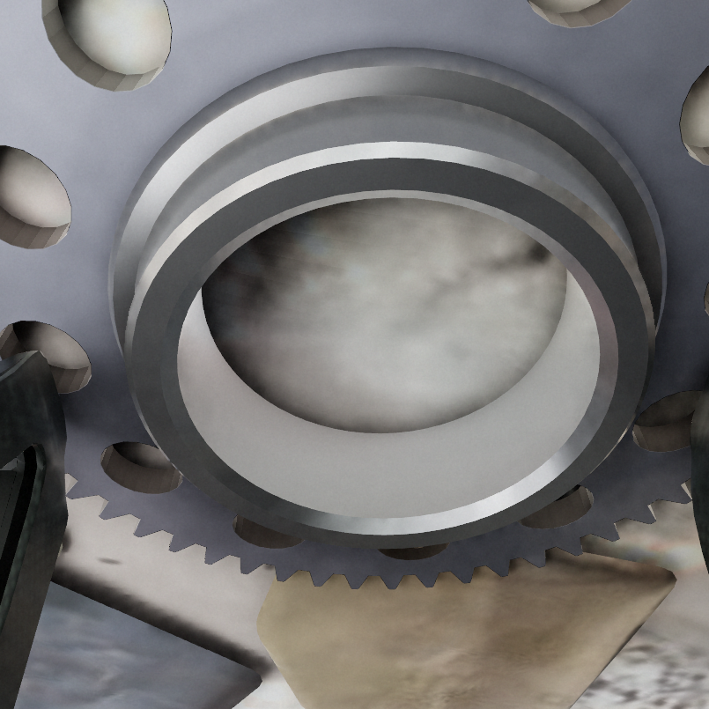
What's farther from the viewpoint: pixel (155, 580) or pixel (56, 537)?
=> For pixel (155, 580) versus pixel (56, 537), the deeper object is pixel (155, 580).
In terms of distance from the camera, does the toothed metal gear at (176, 145) exceed pixel (332, 402)? Return a boolean.
=> False
From the camera, how far is pixel (557, 538) (m)?
=> Relative to the camera, pixel (557, 538) sits at a depth of 0.118 m.
How much distance separates the camera from pixel (562, 489) (m)?
=> The scene depth at pixel (562, 489) is 0.089 m.
How far is pixel (33, 565) from me, looking through this camera (m)?
=> Pixel (33, 565) appears at a camera distance of 0.083 m.
